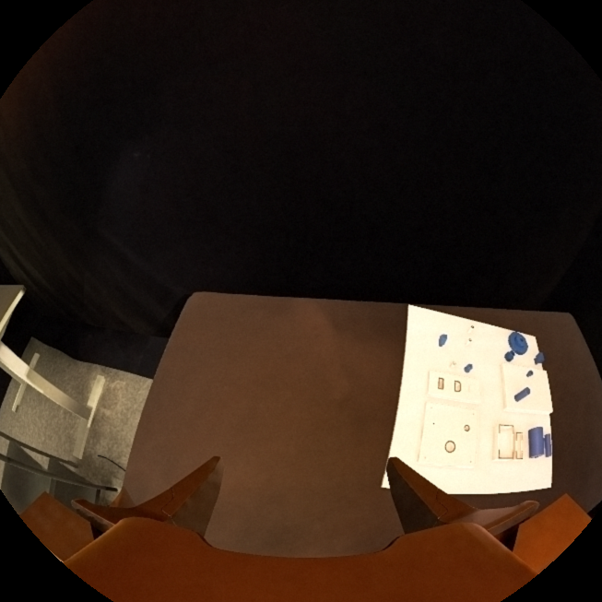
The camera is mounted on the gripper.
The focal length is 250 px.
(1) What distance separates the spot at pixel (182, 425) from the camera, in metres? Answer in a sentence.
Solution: From the lens, the spot at pixel (182, 425) is about 0.366 m away.
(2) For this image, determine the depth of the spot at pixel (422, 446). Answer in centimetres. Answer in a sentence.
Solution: From the lens, the spot at pixel (422, 446) is about 32.1 cm away.
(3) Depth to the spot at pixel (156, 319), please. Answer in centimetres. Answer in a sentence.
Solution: Seen from the camera, the spot at pixel (156, 319) lies at a depth of 133.1 cm.
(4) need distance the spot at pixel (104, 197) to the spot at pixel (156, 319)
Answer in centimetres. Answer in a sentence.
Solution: The spot at pixel (104, 197) and the spot at pixel (156, 319) are 79.9 cm apart.
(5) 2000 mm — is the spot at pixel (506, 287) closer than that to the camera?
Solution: yes
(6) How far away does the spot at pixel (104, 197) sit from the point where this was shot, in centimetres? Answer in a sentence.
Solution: The spot at pixel (104, 197) lies at roughly 73.0 cm from the camera.
